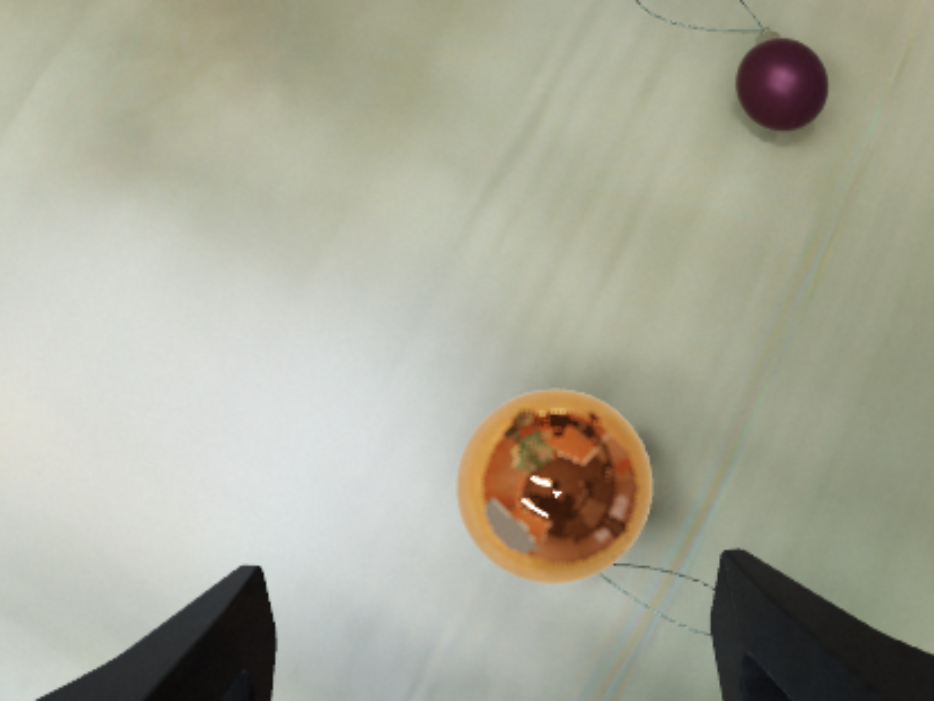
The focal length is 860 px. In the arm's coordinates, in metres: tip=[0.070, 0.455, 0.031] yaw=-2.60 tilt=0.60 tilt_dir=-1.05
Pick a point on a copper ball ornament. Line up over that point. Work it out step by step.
Copper ball ornament: pixel (580, 503)
Spot straight below the gripper: (483, 550)
Gap right in the picture ≈ 0.021 m
Gap up in the picture ≈ 0.011 m
Picture right, in the arm's axes = (cos(yaw), sin(yaw)) = (cos(-2.60), sin(-2.60)) = (-0.857, -0.516)
Picture up, in the arm's axes = (-sin(yaw), cos(yaw)) = (0.516, -0.857)
Move = gap right · picture right + gap up · picture up = 0.021 · (-0.857, -0.516) + 0.011 · (0.516, -0.857) = (-0.012, -0.020) m
New position = tip + move = (0.070, 0.455) + (-0.012, -0.020) = (0.058, 0.435) m
Length of the move = √((-0.012)² + (-0.020)²) = 0.023 m
Already lined up (within 0.02 m)? 0.023 ≥ 0.02, so no
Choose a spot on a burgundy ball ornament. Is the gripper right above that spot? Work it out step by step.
Burgundy ball ornament: pixel (781, 75)
Spot straight below the gripper: (483, 550)
Gap right in the picture ≈ 0.086 m
Gap up in the picture ≈ 0.120 m
Picture right, in the arm's axes = (cos(yaw), sin(yaw)) = (cos(-2.60), sin(-2.60)) = (-0.857, -0.516)
Picture up, in the arm's axes = (-sin(yaw), cos(yaw)) = (0.516, -0.857)
Move = gap right · picture right + gap up · picture up = 0.086 · (-0.857, -0.516) + 0.120 · (0.516, -0.857) = (-0.012, -0.147) m
New position = tip + move = (0.070, 0.455) + (-0.012, -0.147) = (0.058, 0.308) m
Length of the move = √((-0.012)² + (-0.147)²) = 0.147 m
Lined up (within 0.02 m)? 0.147 ≥ 0.02, so no
